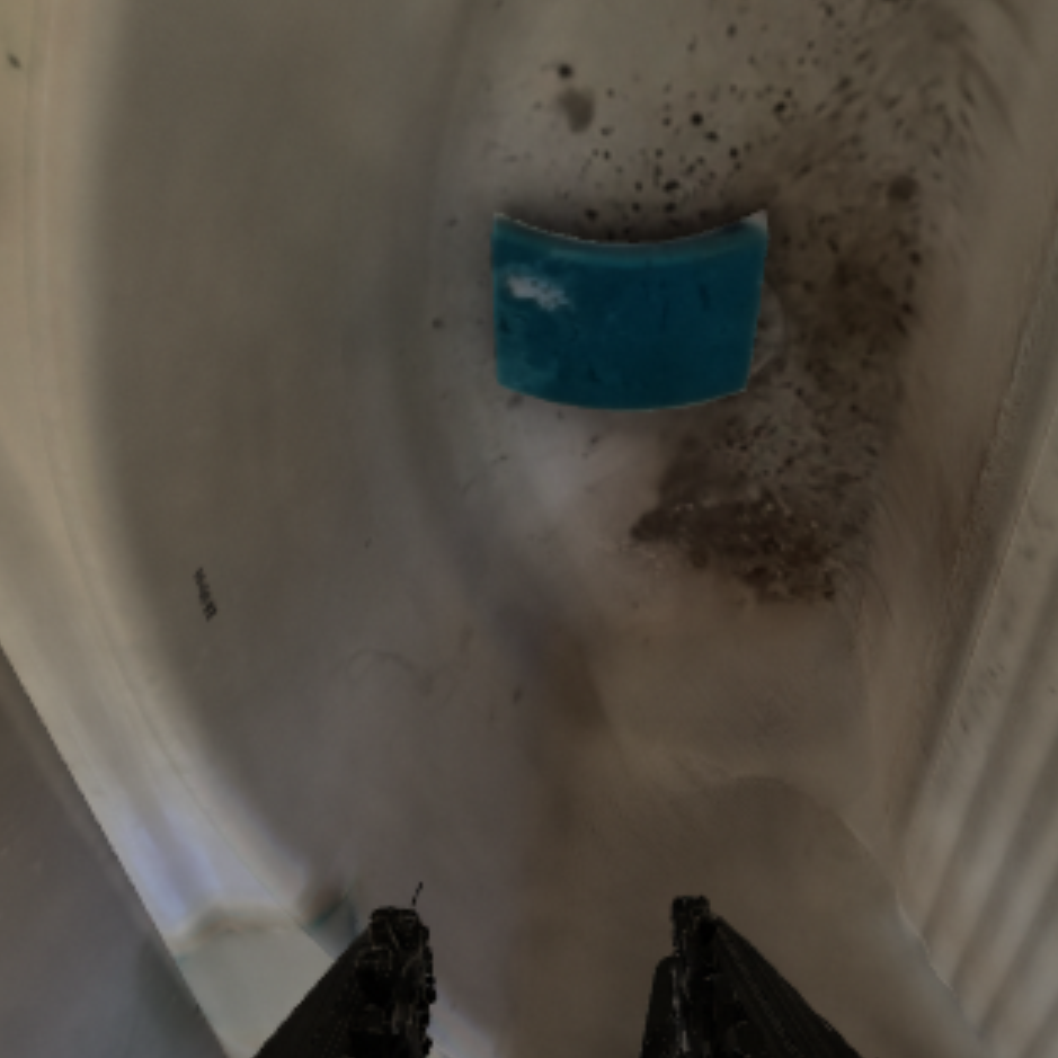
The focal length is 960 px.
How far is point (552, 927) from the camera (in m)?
0.441
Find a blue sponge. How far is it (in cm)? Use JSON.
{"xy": [667, 329], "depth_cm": 41.0}
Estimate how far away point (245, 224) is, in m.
0.265
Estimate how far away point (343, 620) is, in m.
0.382
